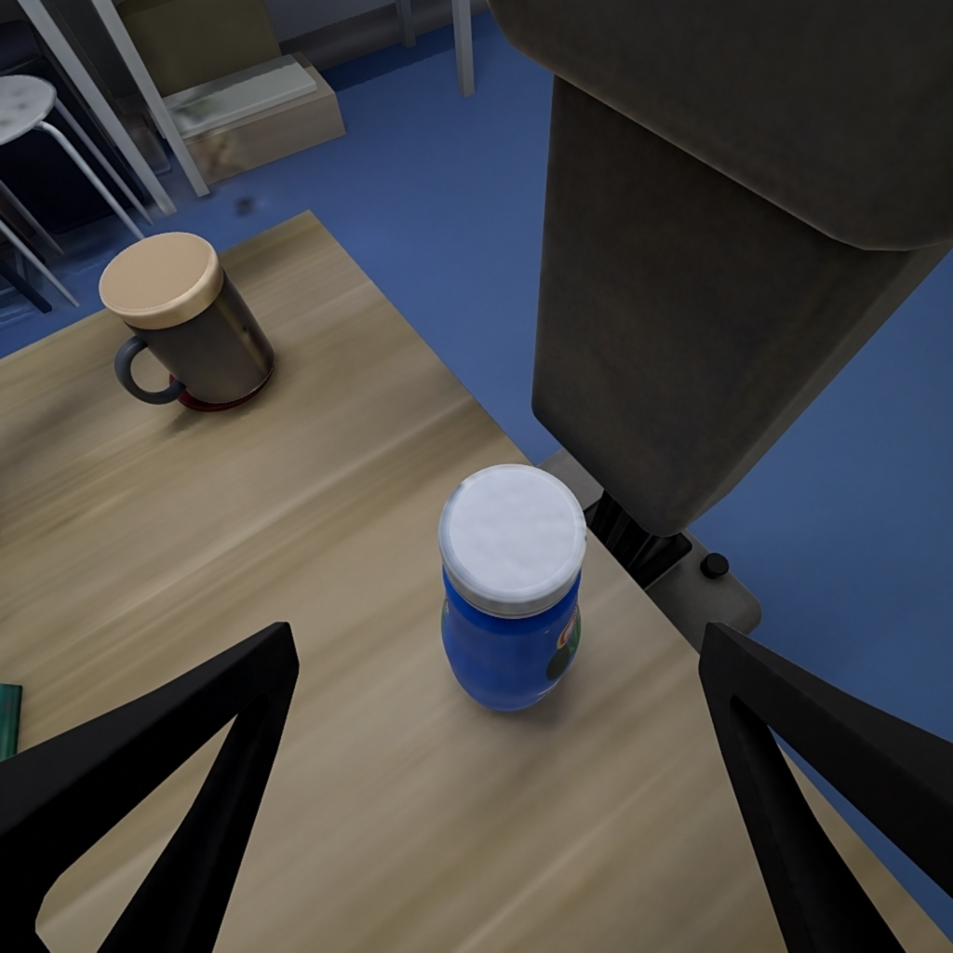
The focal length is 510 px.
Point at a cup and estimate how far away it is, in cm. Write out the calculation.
Location: (171, 268)
Endpoints: (113, 365), (238, 290)
Span in pixels = √((238 − 113)² + (365 − 290)²) = 146 px
True span ≈ 10.3 cm
Depth = focal length × true span ÷ span in pixels = 510 × 10.3 ÷ 146 = 36.0 cm
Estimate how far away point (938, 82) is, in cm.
10.2
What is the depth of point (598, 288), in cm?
27.1
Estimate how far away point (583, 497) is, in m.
0.96
